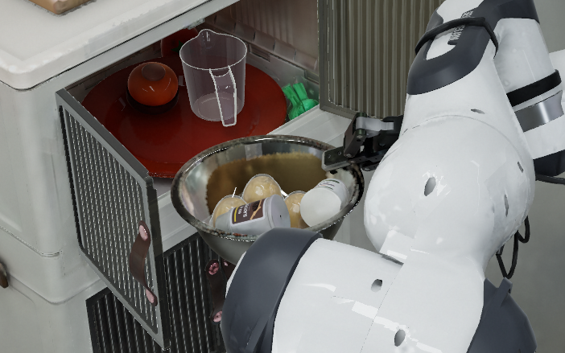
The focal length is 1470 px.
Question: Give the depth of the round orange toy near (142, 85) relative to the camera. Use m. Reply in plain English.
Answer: 1.81 m from the camera.

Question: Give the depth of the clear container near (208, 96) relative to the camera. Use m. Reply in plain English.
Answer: 1.79 m from the camera.

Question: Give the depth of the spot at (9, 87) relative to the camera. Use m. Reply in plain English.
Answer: 1.42 m from the camera.

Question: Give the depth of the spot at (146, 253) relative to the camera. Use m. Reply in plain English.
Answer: 1.35 m from the camera.

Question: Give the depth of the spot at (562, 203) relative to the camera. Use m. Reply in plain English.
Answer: 2.49 m from the camera.

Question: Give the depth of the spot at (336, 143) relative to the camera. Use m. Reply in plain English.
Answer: 1.82 m from the camera.

